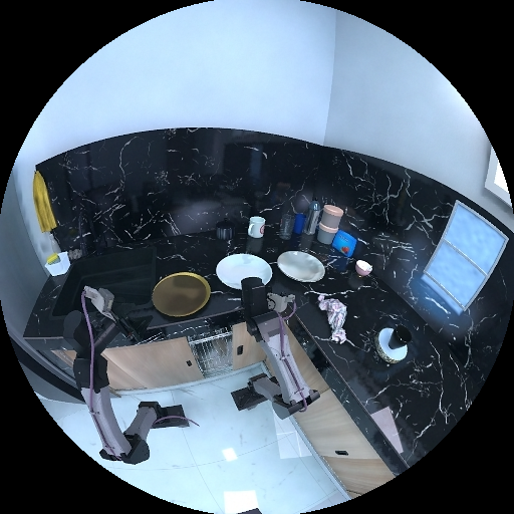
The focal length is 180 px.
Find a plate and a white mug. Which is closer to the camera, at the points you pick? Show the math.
Plate: at (304, 264), depth: about 86.1 cm
White mug: at (256, 229), depth: about 100.8 cm
Comparison: 86.1 < 100.8
Closer to the camera: plate
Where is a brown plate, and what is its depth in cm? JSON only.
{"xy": [185, 301], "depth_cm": 58.5}
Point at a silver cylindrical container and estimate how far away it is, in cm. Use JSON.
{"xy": [311, 225], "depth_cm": 113.5}
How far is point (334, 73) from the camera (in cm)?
67.8
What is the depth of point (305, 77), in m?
0.683
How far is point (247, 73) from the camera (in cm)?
59.2
